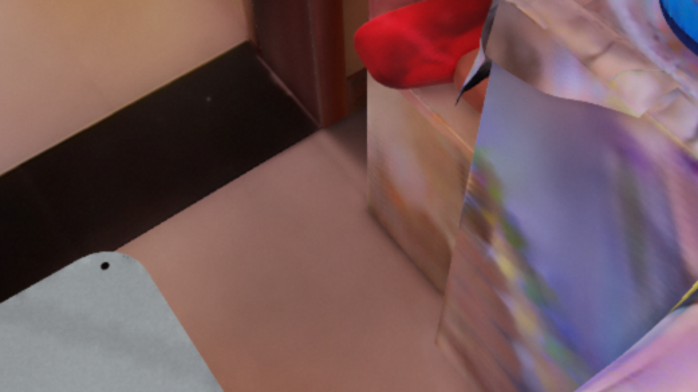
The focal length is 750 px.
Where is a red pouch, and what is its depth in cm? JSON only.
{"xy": [457, 22], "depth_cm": 97.2}
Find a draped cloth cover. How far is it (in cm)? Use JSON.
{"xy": [525, 55], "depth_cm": 62.4}
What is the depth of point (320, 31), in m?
1.31
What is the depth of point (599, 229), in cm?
67.6
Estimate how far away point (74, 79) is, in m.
1.67
